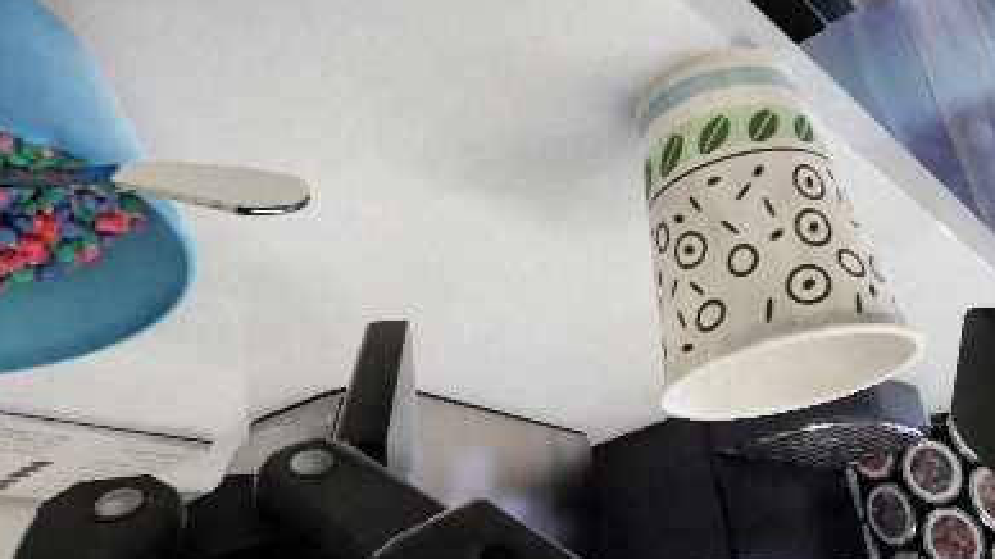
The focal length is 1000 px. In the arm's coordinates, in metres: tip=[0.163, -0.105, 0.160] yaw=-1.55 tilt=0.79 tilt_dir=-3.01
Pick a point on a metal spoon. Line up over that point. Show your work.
Metal spoon: pixel (278, 196)
Spot straight below the gripper: above the picture
Error right in the picture ~ -0.071 m
Error up in the picture ~ -0.035 m
Picture right, in the arm's axes = (cos(yaw), sin(yaw)) = (cos(-1.55), sin(-1.55)) = (0.021, -1.000)
Picture up, in the arm's axes = (-sin(yaw), cos(yaw)) = (1.000, 0.021)
Move = error right * picture right + error up * picture up = -0.071 * (0.021, -1.000) + (-0.035) * (1.000, 0.021) = (-0.036, 0.070) m
New position = tip + move = (0.163, -0.105) + (-0.036, 0.070) = (0.127, -0.035) m
Distance to move = sqrt((-0.036)**2 + 0.070**2) = 0.079 m
Already lined up (within 0.02 m)? 0.079 >= 0.02, so no
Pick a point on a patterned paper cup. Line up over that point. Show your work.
Patterned paper cup: pixel (752, 273)
Spot straight below the gripper: above the picture
Error right in the picture ~ 0.056 m
Error up in the picture ~ -0.121 m
Picture right, in the arm's axes = (cos(yaw), sin(yaw)) = (cos(-1.55), sin(-1.55)) = (0.021, -1.000)
Picture up, in the arm's axes = (-sin(yaw), cos(yaw)) = (1.000, 0.021)
Move = error right * picture right + error up * picture up = 0.056 * (0.021, -1.000) + (-0.121) * (1.000, 0.021) = (-0.120, -0.059) m
New position = tip + move = (0.163, -0.105) + (-0.120, -0.059) = (0.043, -0.164) m
Distance to move = sqrt((-0.120)**2 + (-0.059)**2) = 0.134 m
Already lined up (within 0.02 m)? 0.134 >= 0.02, so no
